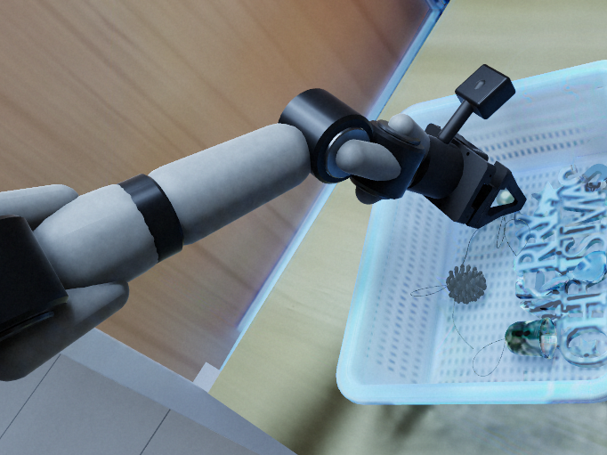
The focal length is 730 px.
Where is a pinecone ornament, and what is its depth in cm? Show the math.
Position in the image: (459, 289)
Endpoints: (452, 297), (477, 271)
Apparent size = sqrt((477 - 452)^2 + (297 - 271)^2) = 36 px
Actual size ≈ 3.7 cm
Distance = focal length * actual size / apparent size = 730 * 3.7 / 36 = 75.0 cm
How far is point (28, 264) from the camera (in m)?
0.435
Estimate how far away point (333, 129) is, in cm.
57.6
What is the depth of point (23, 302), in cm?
42.2
